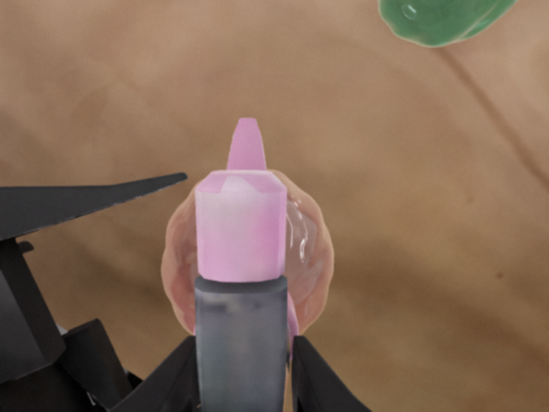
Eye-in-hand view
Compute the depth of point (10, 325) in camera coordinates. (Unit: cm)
14.8 centimetres

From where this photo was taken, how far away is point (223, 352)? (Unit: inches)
2.3 inches

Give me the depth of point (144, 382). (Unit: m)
0.076 metres

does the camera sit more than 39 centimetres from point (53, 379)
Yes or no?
no

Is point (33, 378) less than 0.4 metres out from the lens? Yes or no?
yes

